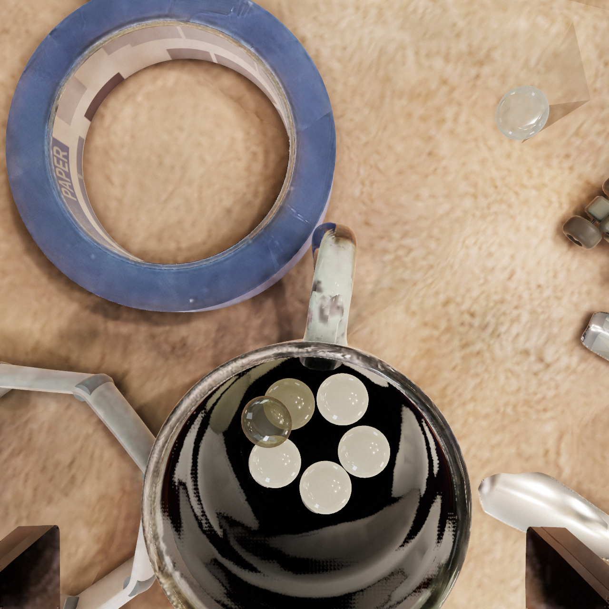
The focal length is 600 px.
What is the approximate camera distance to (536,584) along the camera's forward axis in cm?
10.4

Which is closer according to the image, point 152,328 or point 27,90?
point 27,90

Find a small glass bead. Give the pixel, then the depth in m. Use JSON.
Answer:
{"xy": [526, 102], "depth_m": 0.211}

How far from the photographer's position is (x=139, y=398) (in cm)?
21.4

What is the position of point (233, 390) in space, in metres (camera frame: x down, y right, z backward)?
(0.026, -0.022, -0.184)

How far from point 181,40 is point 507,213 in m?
0.13

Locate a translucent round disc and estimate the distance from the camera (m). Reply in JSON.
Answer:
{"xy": [273, 421], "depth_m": 0.199}

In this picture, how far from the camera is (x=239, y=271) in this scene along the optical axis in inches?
7.62

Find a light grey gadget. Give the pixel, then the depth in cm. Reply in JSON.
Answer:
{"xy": [122, 414], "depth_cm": 19.6}

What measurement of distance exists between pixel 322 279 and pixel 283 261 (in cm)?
5.9

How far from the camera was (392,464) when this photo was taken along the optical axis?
0.21 m

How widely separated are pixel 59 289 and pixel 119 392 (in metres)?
0.05

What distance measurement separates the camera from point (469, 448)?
0.22 meters

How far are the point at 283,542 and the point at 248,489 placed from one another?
0.02 meters

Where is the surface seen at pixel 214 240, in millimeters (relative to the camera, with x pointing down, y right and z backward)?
(-23, -33, -220)

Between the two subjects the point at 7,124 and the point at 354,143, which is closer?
the point at 7,124

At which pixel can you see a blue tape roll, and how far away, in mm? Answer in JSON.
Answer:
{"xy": [71, 225], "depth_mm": 195}

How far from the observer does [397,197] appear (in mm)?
218

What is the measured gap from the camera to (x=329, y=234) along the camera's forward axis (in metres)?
0.14

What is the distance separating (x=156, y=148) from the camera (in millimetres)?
218

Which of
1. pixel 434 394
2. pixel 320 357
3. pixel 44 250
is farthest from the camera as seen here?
pixel 434 394
